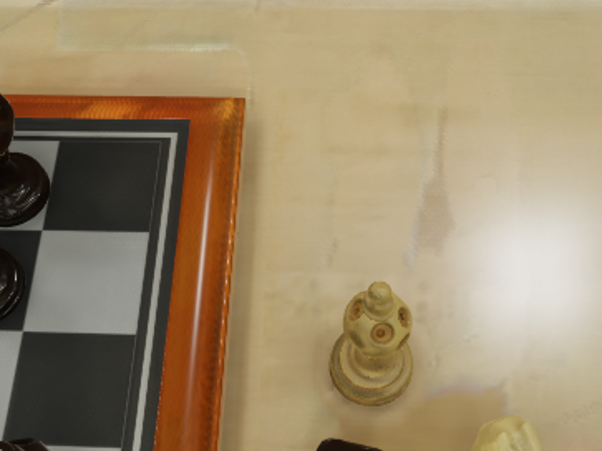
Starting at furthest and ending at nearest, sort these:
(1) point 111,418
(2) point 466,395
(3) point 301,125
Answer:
1. (3) point 301,125
2. (2) point 466,395
3. (1) point 111,418

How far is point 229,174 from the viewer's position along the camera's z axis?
0.37 meters

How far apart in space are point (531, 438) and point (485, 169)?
16.6cm

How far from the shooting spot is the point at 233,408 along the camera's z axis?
345 mm

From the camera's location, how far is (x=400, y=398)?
0.35 meters

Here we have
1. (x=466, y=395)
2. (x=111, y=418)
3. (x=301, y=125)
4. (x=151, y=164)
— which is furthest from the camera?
(x=301, y=125)

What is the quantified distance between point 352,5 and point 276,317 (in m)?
0.15

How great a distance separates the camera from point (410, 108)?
0.41 m

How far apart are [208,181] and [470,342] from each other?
0.11m

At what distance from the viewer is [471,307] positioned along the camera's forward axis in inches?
14.27

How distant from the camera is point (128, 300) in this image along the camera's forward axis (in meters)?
0.34

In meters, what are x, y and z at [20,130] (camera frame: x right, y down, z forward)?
(-0.110, -0.037, 0.379)

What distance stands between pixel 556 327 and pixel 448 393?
4.8 centimetres

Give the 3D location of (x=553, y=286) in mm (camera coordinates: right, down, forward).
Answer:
(93, 22, 366)

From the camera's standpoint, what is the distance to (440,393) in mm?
347

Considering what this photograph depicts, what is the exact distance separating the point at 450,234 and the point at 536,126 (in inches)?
2.48

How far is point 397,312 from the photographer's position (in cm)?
30.5

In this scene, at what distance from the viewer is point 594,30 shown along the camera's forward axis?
1.395 feet

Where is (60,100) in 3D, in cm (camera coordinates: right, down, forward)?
(-9.6, -5.0, 38.6)

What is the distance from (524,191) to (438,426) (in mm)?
103

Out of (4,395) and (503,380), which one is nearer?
(4,395)

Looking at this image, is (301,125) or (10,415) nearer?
(10,415)
